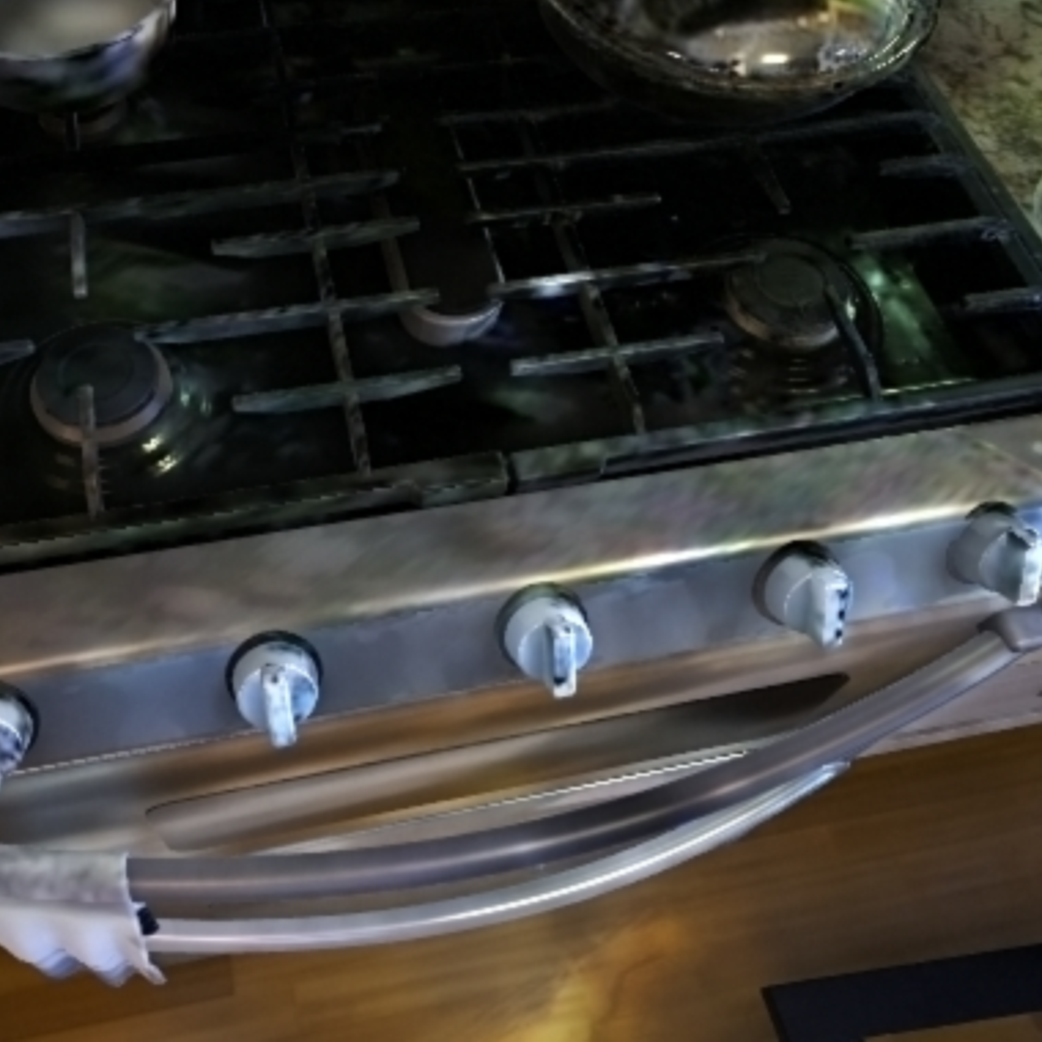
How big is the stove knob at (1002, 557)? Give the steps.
True span ~ 4.1 cm
Edge pixels: (985, 589), (1022, 520)
Span in the image = sqrt((1022 - 985)**2 + (589 - 520)**2) = 78 px
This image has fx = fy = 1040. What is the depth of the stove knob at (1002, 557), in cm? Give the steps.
Depth = focal length * true span / span in the image = 1040 * 4.1 / 78 = 54.7 cm
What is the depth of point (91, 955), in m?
0.61
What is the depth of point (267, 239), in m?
0.62
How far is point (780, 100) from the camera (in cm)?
61.0
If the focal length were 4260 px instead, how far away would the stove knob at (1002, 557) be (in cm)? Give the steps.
Depth = focal length * true span / span in the image = 4260 * 4.1 / 78 = 223.9 cm
